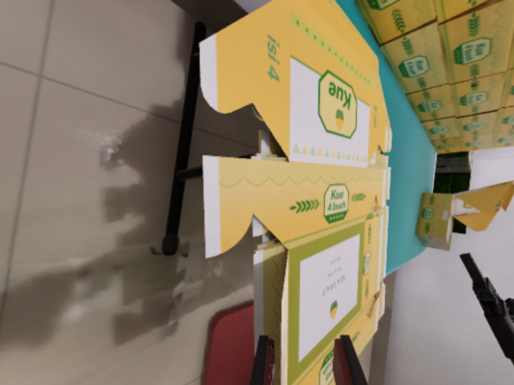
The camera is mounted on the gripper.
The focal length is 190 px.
For the TCP to aim directly at the yellow box located at column 427, row 68, the required in-plane correction is 0.212 meters to the right and 0.214 meters up.
Depth-wise, along the approach, the yellow box located at column 427, row 68 lies in front of the fingers by 0.274 meters.
To center on the surface at column 343, row 172, the arm must translate right.
Looking down the gripper's axis, the fingertips are behind the surface at column 343, row 172 by 0.129 meters.
To line up with the surface at column 249, row 70, the gripper must shift left.
